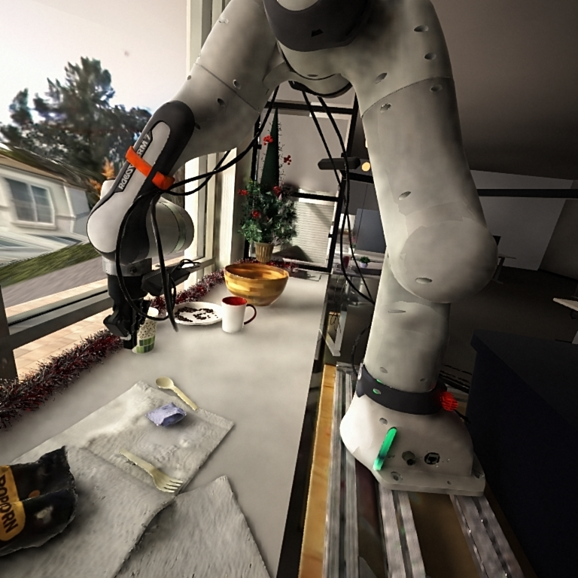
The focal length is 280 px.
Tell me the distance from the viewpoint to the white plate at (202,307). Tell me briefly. Depth: 116.0 centimeters.
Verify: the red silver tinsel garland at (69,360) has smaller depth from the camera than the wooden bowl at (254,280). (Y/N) Y
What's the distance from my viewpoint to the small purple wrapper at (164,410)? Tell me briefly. I'd estimate 58.4 centimeters.
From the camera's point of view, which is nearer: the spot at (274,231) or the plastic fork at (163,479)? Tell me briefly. Should be the plastic fork at (163,479).
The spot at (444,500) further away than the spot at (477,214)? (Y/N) Y
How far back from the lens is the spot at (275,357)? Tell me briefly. Around 86.4 centimeters.
